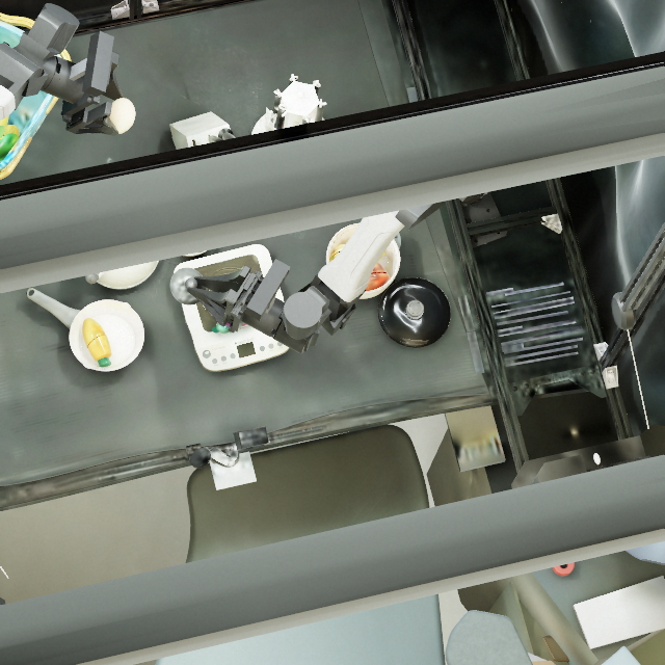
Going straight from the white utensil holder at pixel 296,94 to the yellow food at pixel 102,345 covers 1.6 feet.
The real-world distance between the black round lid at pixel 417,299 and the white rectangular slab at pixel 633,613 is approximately 2.1 feet.
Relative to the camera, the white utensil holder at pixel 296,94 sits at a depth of 12.6 feet.
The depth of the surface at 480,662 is 13.0 feet.
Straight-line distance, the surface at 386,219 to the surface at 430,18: 2.0 feet.
